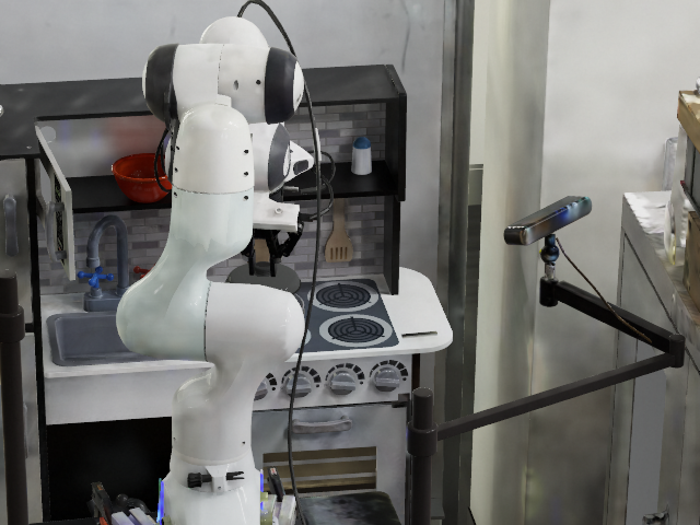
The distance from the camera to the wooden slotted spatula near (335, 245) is 4.72 m.
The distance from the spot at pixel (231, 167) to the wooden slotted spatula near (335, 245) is 0.96 m.
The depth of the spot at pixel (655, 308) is 4.39 m.
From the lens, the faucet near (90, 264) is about 4.54 m away.
